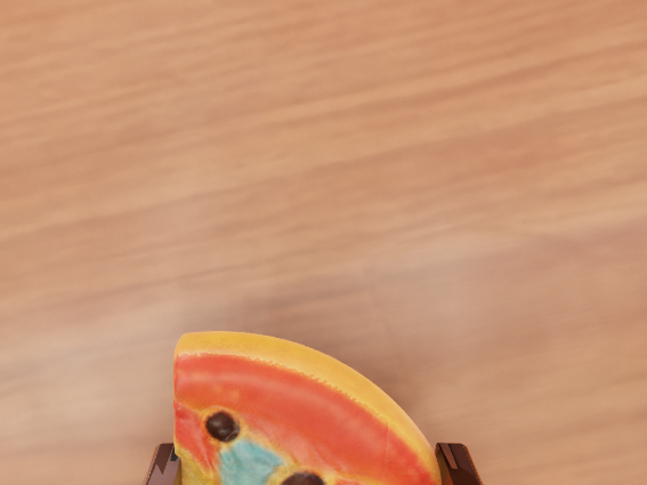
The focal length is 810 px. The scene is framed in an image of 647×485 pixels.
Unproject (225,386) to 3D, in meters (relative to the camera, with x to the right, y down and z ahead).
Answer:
(-0.020, 0.030, 0.165)

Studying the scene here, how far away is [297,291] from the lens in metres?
0.206

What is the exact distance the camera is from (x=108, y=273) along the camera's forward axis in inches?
7.97

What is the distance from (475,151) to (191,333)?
0.268ft

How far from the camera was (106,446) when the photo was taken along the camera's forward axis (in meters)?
0.214

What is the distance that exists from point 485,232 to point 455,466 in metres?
0.062

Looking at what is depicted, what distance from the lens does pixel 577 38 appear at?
0.636ft

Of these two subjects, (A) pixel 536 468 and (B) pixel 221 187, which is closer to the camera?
(B) pixel 221 187

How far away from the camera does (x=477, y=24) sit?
0.192 meters

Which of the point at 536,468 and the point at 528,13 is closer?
the point at 528,13

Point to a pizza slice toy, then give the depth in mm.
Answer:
[305, 438], 169 mm

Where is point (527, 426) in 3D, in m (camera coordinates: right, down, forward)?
(0.054, 0.049, 0.217)

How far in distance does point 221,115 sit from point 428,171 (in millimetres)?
52

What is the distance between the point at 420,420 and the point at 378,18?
103 mm

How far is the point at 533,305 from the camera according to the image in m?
0.209

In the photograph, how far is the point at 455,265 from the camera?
0.206 meters

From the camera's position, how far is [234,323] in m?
0.207
